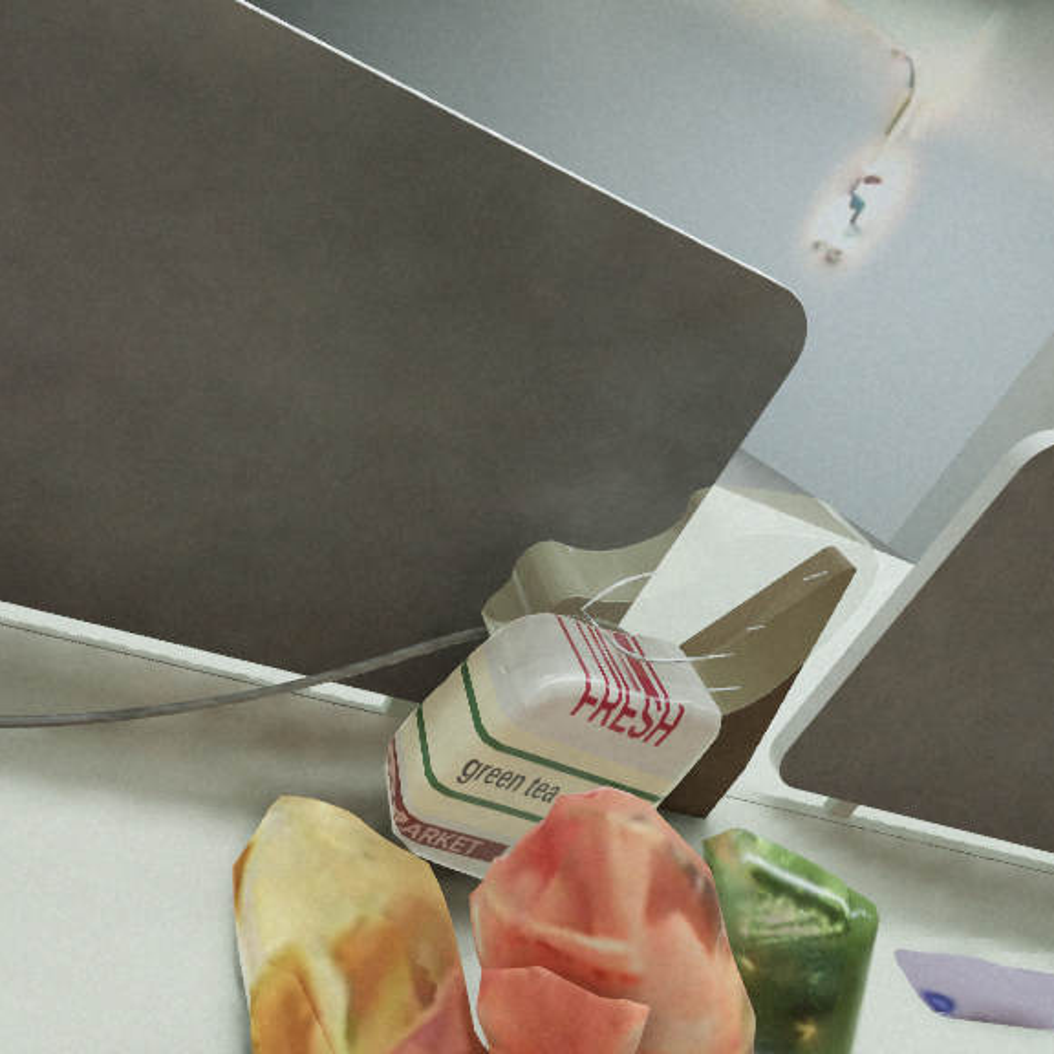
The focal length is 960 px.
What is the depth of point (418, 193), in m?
0.437
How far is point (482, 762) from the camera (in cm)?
46.6
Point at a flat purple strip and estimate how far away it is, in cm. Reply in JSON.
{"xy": [1010, 1003], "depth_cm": 64.3}
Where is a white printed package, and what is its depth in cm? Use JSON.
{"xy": [590, 677], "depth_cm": 46.6}
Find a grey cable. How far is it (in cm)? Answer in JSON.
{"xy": [429, 645], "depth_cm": 53.0}
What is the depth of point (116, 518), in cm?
49.5
